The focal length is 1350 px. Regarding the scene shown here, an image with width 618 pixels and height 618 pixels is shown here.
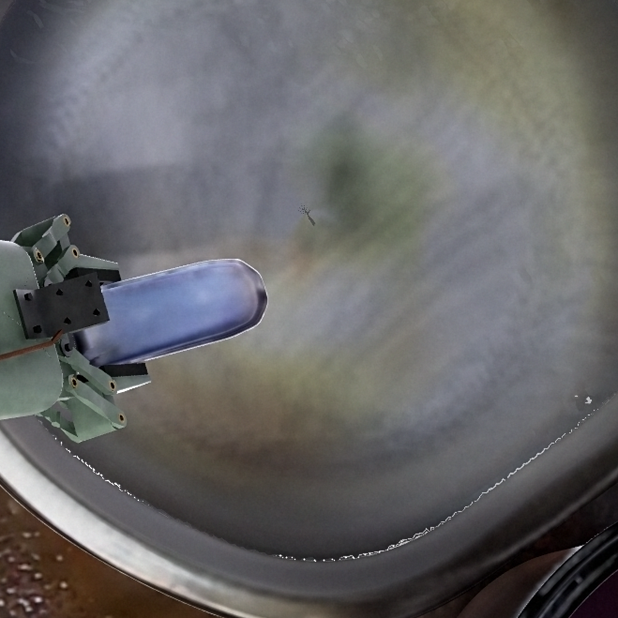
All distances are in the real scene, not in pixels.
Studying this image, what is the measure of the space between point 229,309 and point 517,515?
0.721 feet

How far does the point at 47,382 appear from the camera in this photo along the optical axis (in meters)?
0.713

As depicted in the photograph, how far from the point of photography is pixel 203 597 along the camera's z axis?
0.799 metres

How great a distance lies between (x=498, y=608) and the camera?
85.4 cm

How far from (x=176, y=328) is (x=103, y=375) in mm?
80

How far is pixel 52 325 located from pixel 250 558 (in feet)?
0.700

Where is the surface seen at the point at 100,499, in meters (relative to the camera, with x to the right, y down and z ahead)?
(-0.125, 0.114, 0.814)

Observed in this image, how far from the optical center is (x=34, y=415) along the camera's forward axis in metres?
0.836

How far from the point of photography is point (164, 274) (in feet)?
2.751

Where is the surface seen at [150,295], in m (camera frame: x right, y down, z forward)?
(-0.098, -0.008, 0.841)

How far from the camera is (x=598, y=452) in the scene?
854mm

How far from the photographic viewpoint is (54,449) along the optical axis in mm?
826

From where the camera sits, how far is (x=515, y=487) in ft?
2.833

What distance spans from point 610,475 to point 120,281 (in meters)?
0.328

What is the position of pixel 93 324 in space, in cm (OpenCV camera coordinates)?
(-11.5, 0.8, 72.0)

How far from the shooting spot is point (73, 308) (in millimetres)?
721

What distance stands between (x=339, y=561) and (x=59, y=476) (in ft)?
0.605
